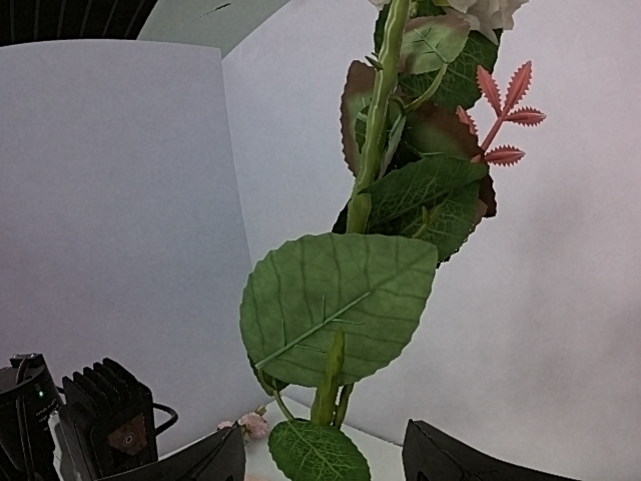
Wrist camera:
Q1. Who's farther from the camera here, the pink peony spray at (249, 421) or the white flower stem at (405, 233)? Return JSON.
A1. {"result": "pink peony spray"}

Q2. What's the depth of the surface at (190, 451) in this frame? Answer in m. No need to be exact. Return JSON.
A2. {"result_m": 0.05}

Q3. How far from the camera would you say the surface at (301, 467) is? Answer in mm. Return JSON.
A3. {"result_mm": 47}

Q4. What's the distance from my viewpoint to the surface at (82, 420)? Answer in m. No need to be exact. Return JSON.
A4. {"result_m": 0.07}

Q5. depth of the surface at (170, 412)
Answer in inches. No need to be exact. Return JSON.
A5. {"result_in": 7}

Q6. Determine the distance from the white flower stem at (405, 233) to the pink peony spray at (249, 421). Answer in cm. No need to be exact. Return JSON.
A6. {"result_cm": 72}

